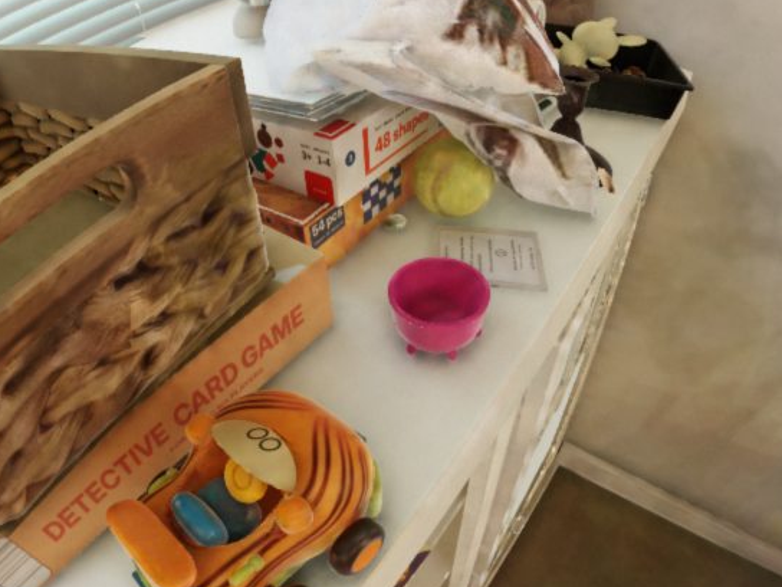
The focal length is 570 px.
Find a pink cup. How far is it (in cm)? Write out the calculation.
Position in the image: (457, 301)
Edges: (391, 309), (487, 309)
Size in pixels = 487 − 391 = 96 px
Actual size ≈ 5.3 cm
Distance from the camera = focal length × actual size / size in pixels = 570 × 5.3 / 96 = 31.5 cm
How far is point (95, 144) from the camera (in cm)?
16.4
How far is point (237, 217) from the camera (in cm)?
24.5
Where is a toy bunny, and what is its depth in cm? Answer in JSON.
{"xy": [600, 41], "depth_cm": 57.6}
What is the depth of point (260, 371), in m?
0.31
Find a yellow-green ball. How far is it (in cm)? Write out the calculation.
Position in the image: (439, 173)
Edges: (421, 154), (481, 208)
Size in pixels = √((481 − 421)² + (208 − 154)²) = 81 px
Actual size ≈ 5.8 cm
Distance from the camera = focal length × actual size / size in pixels = 570 × 5.8 / 81 = 40.8 cm
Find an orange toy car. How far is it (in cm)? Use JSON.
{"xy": [191, 566], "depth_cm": 19.0}
